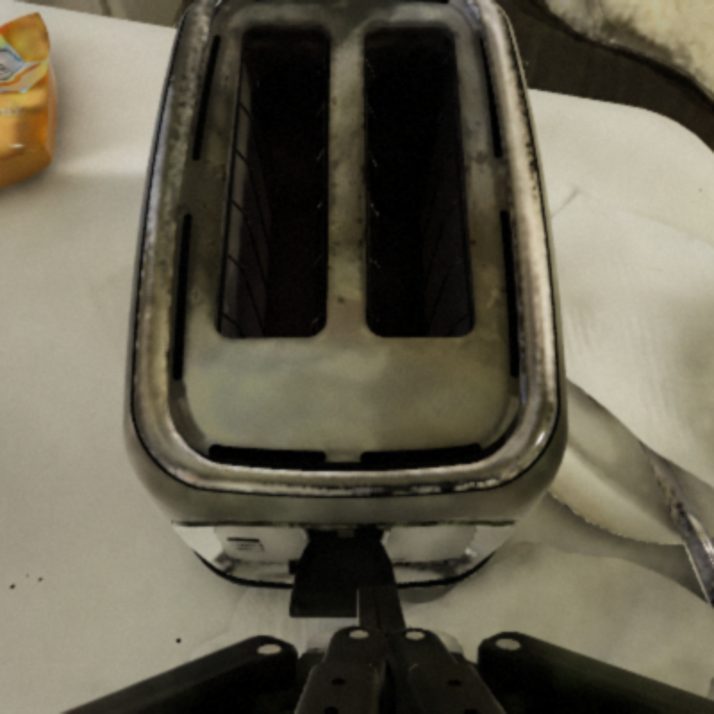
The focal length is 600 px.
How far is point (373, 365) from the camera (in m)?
0.19
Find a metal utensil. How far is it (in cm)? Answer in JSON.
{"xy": [675, 497], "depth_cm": 33.1}
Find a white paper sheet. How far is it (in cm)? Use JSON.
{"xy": [684, 368], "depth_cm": 35.8}
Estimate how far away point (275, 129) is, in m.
0.29
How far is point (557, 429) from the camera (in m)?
0.18
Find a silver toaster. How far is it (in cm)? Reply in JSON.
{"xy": [382, 327], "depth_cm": 31.8}
